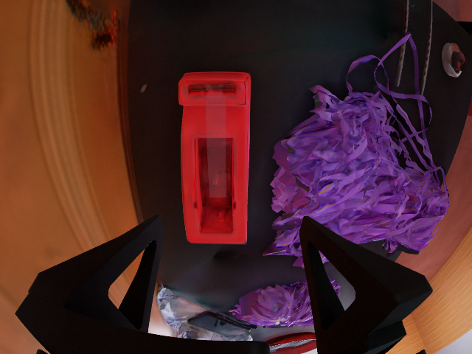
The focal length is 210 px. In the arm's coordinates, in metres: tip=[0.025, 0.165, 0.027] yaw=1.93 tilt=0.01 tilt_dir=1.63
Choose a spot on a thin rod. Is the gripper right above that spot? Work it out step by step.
Thin rod: pixel (424, 77)
Where the gripper would land: (231, 156)
Gap right in the image ≈ 0.237 m
Gap up in the image ≈ 0.113 m
Image right, in the arm's axes = (cos(yaw), sin(yaw)) = (cos(1.93), sin(1.93)) = (-0.352, 0.936)
Image up, in the arm's axes = (-sin(yaw), cos(yaw)) = (-0.936, -0.352)
Move = gap right * image right + gap up * image up = 0.237 * (-0.352, 0.936) + 0.113 * (-0.936, -0.352) = (-0.189, 0.182) m
New position = tip + move = (0.025, 0.165) + (-0.189, 0.182) = (-0.164, 0.347) m
Length of the move = sqrt((-0.189)^2 + 0.182^2) = 0.262 m
Lined up (within 0.02 m)? 0.262 >= 0.02, so no
